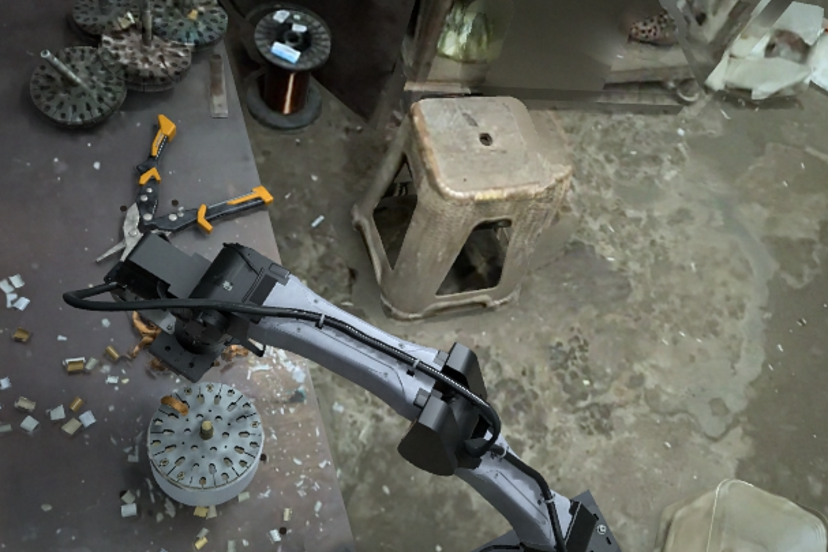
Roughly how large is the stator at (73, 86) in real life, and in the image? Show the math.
Actual size ≈ 12.7 cm
Edge pixels: (30, 86), (125, 86)
Apparent size = 125 - 30 = 95 px
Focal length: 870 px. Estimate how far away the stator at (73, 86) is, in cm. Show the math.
Depth = focal length * actual size / apparent size = 870 * 12.7 / 95 = 116.3 cm
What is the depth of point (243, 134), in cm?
130.8
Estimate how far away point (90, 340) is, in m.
1.122
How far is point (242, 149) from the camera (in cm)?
129.7
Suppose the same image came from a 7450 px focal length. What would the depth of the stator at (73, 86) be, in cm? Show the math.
Depth = focal length * actual size / apparent size = 7450 * 12.7 / 95 = 995.9 cm
